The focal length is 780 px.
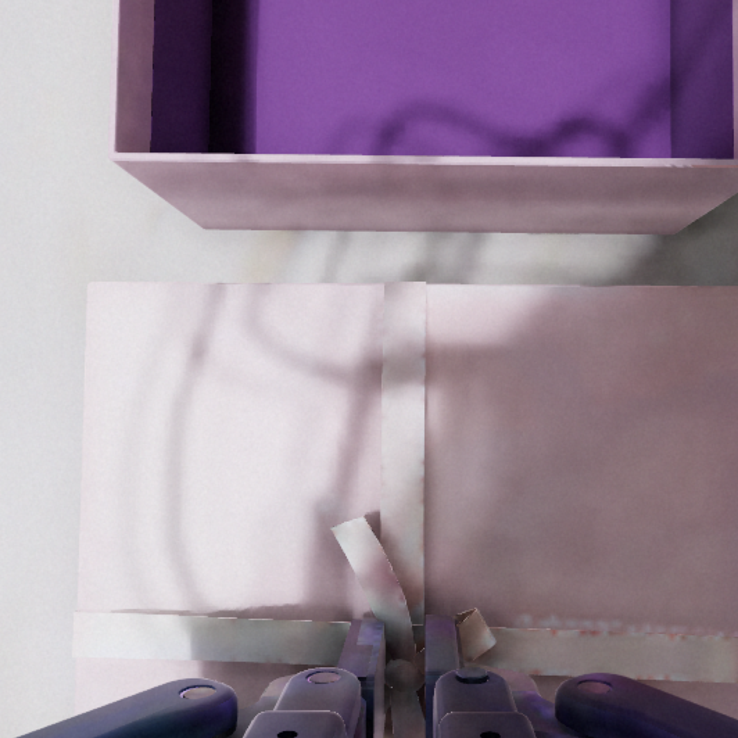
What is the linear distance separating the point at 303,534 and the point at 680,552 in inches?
3.25

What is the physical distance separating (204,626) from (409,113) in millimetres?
153

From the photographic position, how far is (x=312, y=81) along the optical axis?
23.5cm

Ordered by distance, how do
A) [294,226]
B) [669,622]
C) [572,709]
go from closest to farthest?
[572,709]
[669,622]
[294,226]

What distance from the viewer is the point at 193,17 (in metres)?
0.220

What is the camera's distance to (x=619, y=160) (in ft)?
0.527

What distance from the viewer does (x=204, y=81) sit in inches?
9.12

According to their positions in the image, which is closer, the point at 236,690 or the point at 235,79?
the point at 236,690

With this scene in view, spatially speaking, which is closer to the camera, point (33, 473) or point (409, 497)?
point (409, 497)

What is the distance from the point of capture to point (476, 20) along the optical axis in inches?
9.14

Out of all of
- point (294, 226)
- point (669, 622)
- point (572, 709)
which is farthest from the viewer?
point (294, 226)

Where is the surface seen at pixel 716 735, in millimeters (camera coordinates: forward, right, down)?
(98, 45, 47)

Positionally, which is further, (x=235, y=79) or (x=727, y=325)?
(x=235, y=79)

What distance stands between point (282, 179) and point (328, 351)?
4.1 centimetres

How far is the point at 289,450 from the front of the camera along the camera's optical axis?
17.5 cm

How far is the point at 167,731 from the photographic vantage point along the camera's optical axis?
0.111m

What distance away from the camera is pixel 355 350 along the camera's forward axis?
6.86 inches

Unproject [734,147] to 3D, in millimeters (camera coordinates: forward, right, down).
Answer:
(178, 86, -52)

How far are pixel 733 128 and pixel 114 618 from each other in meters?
0.179

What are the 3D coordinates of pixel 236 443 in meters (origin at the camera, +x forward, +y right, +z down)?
(0.176, -0.029, 0.016)

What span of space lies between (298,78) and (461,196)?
0.077 meters

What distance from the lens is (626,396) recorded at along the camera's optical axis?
16.9cm

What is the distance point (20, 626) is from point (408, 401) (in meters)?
0.147
